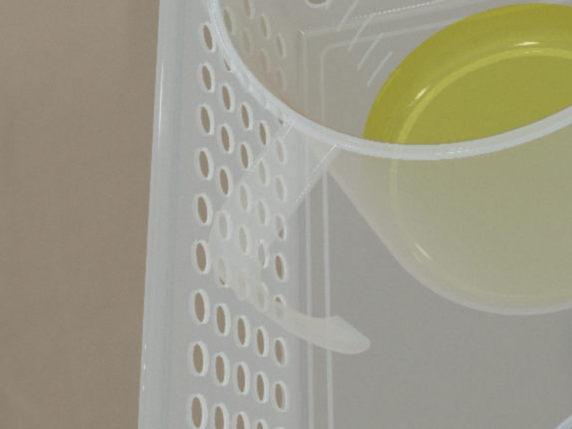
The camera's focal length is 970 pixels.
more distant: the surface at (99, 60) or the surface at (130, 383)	The surface at (99, 60).
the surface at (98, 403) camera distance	0.288 metres.
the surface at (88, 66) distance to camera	0.336 metres.
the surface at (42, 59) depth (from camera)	0.345 metres.
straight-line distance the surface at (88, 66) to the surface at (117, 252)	0.072 metres.
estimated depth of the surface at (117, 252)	0.305 metres.
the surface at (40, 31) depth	0.350 metres.
